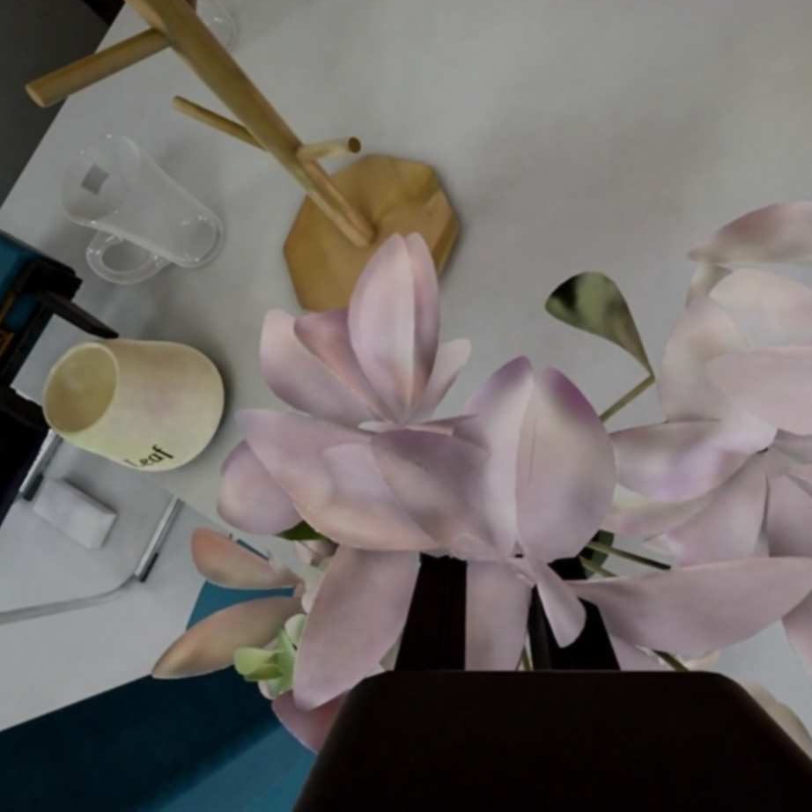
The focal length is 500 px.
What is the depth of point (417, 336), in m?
0.10
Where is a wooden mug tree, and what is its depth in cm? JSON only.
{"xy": [381, 203], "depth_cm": 44.4}
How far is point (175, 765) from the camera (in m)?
0.46
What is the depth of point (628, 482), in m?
0.09
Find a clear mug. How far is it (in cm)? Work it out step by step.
Pixel: (163, 220)
Endpoints: (89, 264), (170, 178)
Apparent span = √((170 - 89)² + (264 - 178)²) = 118 px
True span ≈ 10.0 cm
Distance from the camera = focal length · true span / apparent span = 500 · 10.0 / 118 = 42.4 cm
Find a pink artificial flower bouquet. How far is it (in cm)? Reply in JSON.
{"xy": [375, 402], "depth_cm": 11.3}
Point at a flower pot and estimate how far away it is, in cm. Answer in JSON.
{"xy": [125, 400], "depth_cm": 36.3}
